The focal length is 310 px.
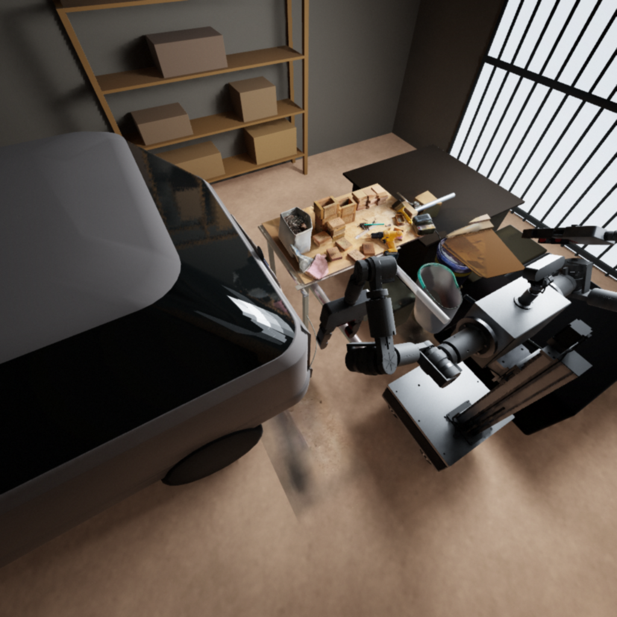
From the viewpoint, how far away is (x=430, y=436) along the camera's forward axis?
5.580 ft

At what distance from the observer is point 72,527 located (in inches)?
55.64

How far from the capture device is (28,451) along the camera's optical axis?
987mm

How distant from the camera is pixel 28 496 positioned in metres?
1.051

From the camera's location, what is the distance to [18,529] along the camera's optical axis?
116.8 cm

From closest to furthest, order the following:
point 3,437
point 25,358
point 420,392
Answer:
point 25,358
point 3,437
point 420,392

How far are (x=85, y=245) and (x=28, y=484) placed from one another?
819 millimetres

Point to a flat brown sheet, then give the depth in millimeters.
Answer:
(490,250), 2039 millimeters

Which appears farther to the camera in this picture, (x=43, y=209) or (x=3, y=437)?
(x=43, y=209)

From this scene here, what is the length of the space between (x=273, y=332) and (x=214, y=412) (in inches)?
16.46

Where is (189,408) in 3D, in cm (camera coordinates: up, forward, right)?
(-39.0, 120.5, -46.3)

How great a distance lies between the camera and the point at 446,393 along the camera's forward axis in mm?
1844

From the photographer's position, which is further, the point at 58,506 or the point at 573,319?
the point at 573,319

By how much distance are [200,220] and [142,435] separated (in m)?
0.969

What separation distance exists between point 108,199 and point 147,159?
1.759ft

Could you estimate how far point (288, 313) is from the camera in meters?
1.425

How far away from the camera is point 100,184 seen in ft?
4.131

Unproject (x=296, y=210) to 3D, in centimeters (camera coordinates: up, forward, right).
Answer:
(58.6, 185.2, -7.4)
